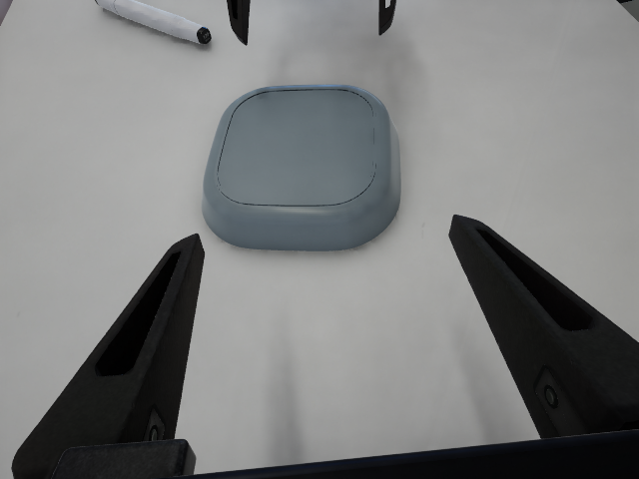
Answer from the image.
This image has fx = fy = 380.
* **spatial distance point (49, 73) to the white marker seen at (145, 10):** 10 cm.
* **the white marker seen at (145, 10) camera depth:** 35 cm.
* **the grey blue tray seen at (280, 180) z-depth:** 22 cm.
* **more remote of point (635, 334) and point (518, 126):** Point (518, 126).
